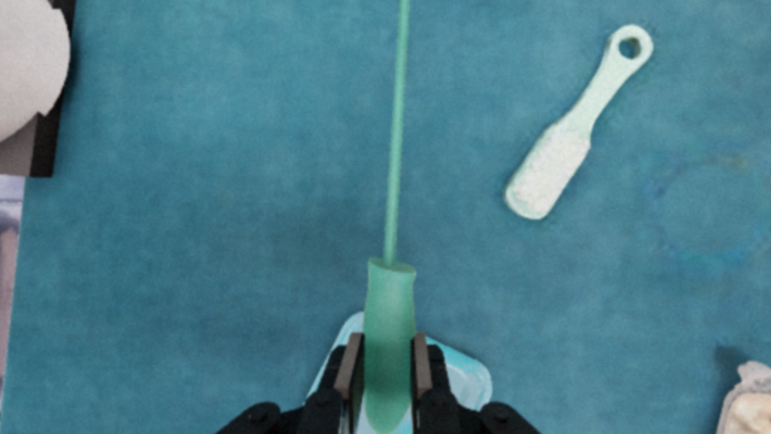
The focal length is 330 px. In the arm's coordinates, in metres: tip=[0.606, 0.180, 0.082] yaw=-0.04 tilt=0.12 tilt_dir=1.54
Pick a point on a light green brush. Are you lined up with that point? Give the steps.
Light green brush: at (539, 182)
Where the gripper would land: (388, 357)
Gap right in the image ≈ 0.099 m
Gap up in the image ≈ 0.078 m
Image right, in the arm's axes = (cos(yaw), sin(yaw)) = (cos(-0.04), sin(-0.04)) = (0.999, -0.040)
Image up, in the arm's axes = (-sin(yaw), cos(yaw)) = (0.040, 0.999)
Move = gap right × image right + gap up × image up = 0.099 × (0.999, -0.040) + 0.078 × (0.040, 0.999) = (0.102, 0.074) m
Goal = tip + move = (0.606, 0.180) + (0.102, 0.074) = (0.708, 0.254) m
Length of the move = √(0.102² + 0.074²) = 0.126 m
Lined up (within 0.02 m)? 0.126 ≥ 0.02, so no
